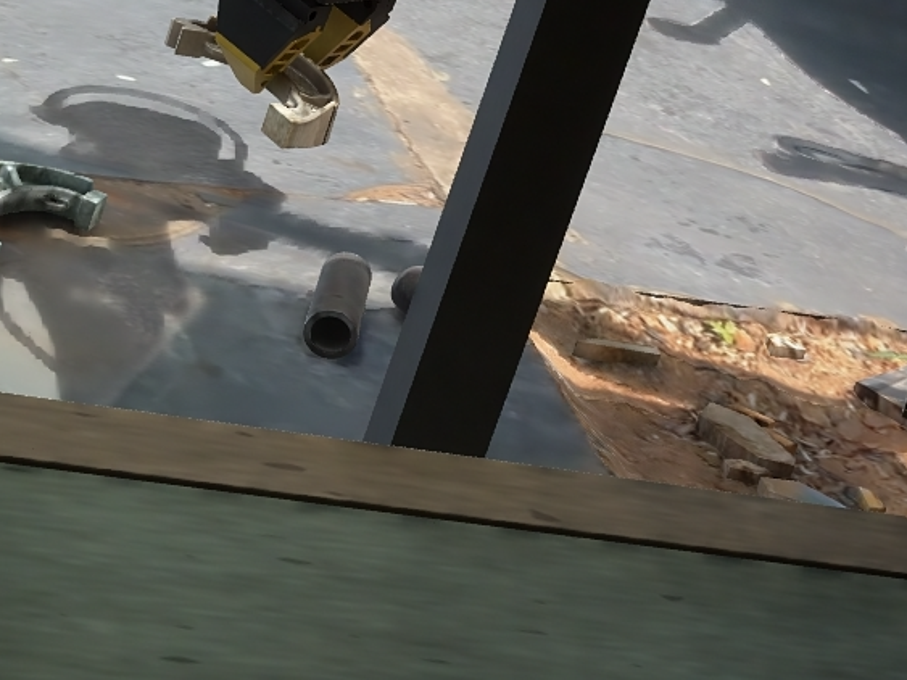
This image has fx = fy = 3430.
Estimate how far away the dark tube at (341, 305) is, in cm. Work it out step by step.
True size ≈ 2.7 cm
Edges: (312, 299), (363, 311)
Size in the image = sqrt((363 - 312)^2 + (311 - 299)^2) = 52 px
Distance from the camera = focal length * true size / size in the image = 3430 * 2.7 / 52 = 178.1 cm
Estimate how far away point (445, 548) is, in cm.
125.9
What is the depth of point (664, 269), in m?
2.010
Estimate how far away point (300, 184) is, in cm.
195.7
